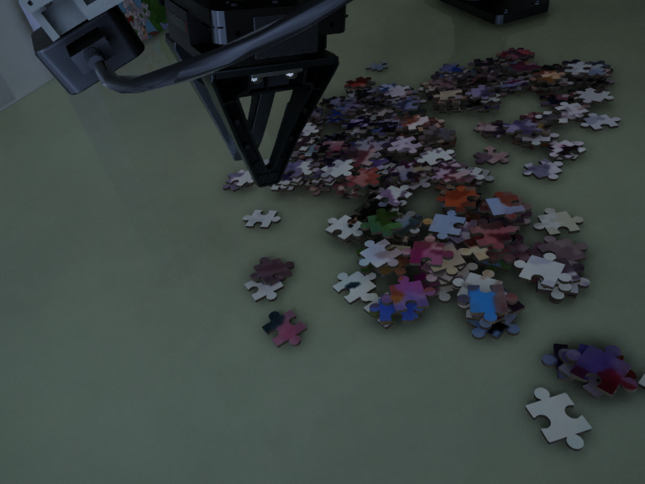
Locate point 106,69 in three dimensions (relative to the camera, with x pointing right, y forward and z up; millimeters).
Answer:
(-81, 184, 65)

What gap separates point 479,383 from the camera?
22.1 centimetres

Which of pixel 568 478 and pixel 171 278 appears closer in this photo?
pixel 568 478

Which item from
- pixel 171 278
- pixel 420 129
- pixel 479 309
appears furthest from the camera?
pixel 420 129

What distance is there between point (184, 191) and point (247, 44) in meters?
0.277

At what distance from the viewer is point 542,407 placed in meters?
0.205

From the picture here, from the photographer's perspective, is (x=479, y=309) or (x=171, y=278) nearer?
(x=479, y=309)

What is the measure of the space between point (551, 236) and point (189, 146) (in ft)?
1.048

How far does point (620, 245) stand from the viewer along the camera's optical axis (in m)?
0.270

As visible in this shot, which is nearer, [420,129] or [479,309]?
[479,309]

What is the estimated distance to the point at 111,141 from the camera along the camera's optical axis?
494 millimetres

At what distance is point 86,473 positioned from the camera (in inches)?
8.63

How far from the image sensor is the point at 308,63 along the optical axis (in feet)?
0.787

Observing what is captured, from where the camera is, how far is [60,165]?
0.471 metres

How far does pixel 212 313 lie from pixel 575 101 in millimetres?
322

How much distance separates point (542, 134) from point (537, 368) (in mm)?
196

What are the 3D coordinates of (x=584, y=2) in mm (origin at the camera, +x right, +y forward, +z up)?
(304, 571, 277)

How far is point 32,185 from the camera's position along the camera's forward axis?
0.449 m

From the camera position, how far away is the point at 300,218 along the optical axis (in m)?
0.340

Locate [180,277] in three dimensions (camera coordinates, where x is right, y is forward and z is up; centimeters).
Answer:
(-9.0, 31.2, -2.3)

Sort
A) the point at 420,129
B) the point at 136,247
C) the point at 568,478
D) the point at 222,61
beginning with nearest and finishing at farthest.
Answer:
the point at 222,61 → the point at 568,478 → the point at 136,247 → the point at 420,129

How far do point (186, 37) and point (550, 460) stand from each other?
0.793ft

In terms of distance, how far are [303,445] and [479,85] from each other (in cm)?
33.7
